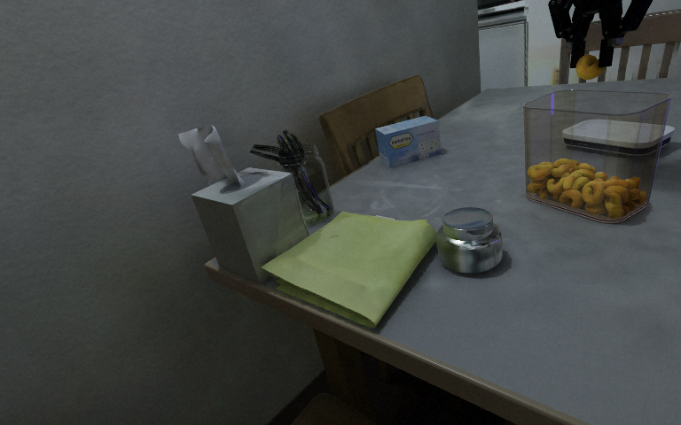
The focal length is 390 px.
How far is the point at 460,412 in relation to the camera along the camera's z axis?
112.6 cm

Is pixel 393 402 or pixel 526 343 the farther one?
pixel 393 402

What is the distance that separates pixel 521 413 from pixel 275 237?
36.9cm

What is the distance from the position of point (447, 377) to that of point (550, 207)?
352mm

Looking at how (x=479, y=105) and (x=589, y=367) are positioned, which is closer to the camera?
(x=589, y=367)

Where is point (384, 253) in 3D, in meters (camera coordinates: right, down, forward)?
(0.058, 0.054, 0.510)

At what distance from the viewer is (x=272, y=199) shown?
1.807 ft

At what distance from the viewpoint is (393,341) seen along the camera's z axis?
1.351 feet

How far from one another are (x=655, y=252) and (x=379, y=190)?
0.443 metres

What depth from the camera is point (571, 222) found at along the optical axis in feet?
1.783

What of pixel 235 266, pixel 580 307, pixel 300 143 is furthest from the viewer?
pixel 300 143

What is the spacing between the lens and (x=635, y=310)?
38.5 cm

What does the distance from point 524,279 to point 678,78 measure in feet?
3.375

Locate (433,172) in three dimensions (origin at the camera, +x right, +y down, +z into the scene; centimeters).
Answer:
(19.3, -8.4, 80.7)

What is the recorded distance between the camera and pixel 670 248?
456mm

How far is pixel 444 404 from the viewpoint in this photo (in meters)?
1.158

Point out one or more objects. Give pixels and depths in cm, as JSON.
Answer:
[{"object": "clear food container", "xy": [570, 142], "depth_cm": 51.9}, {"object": "chair", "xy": [384, 104], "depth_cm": 107.3}, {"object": "blue tea box", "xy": [418, 136], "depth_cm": 86.1}, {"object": "yellow green cloth", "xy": [369, 279], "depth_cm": 47.7}, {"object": "tissue box", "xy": [255, 199], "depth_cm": 52.9}, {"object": "puff", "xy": [583, 72], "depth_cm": 56.9}]

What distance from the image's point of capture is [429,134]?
864 millimetres
